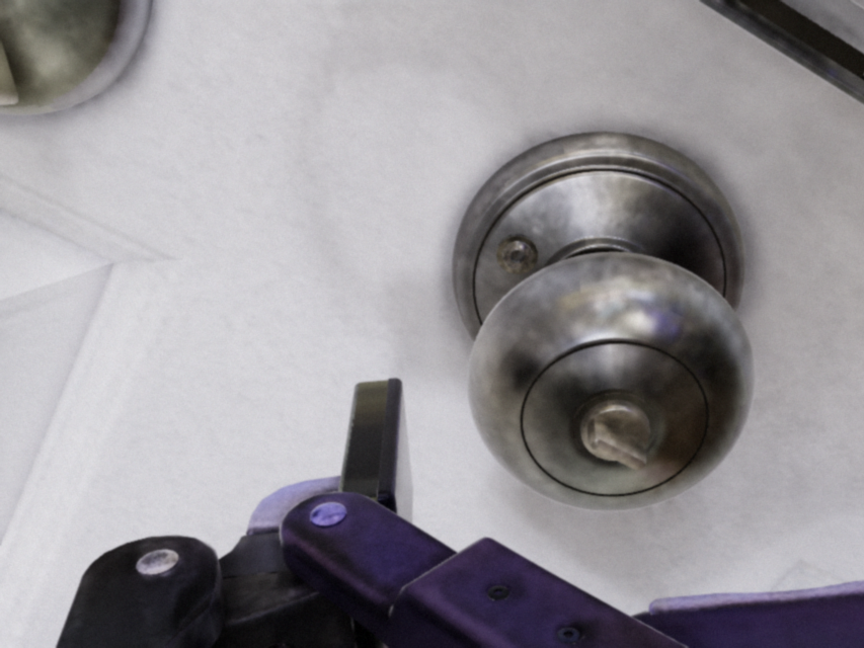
Lining the jaws up with the surface at (x=275, y=28) requires a translation of 69 mm left and 59 mm up.
Measured along the approach axis, the fingertips are short of the surface at (x=45, y=609) by 84 mm.
To point right at the surface at (x=45, y=609), I need to shift 154 mm left and 104 mm down.
To line up with the surface at (x=450, y=231), the gripper must shift left.
To be level with the surface at (x=275, y=28), the gripper must still advance 52 mm.
Looking down the gripper's axis, the fingertips are behind the surface at (x=450, y=231) by 55 mm.
In the wrist camera frame, the gripper points at the surface at (x=450, y=231) by going up.
